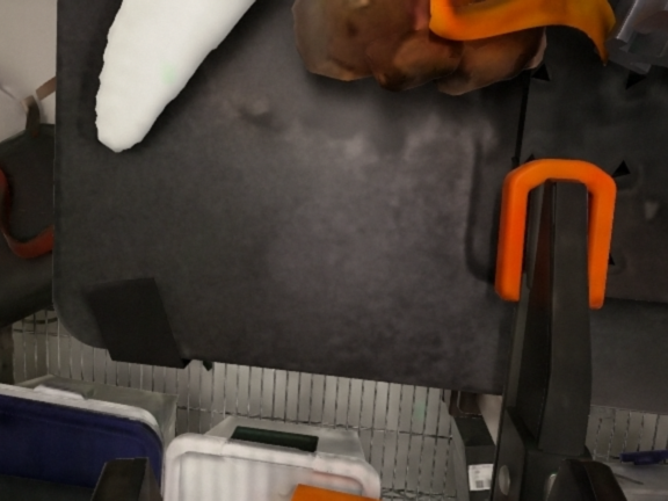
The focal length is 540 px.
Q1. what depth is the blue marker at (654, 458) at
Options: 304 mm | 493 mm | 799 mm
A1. 799 mm

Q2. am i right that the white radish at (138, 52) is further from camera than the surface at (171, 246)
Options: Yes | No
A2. No

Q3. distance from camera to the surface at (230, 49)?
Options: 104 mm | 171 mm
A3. 171 mm

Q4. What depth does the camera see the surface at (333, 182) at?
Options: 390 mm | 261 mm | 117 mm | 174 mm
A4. 174 mm

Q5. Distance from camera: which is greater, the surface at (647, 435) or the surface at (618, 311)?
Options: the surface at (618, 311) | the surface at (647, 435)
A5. the surface at (647, 435)

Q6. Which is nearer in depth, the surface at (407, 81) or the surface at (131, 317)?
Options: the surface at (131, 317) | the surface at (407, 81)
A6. the surface at (407, 81)

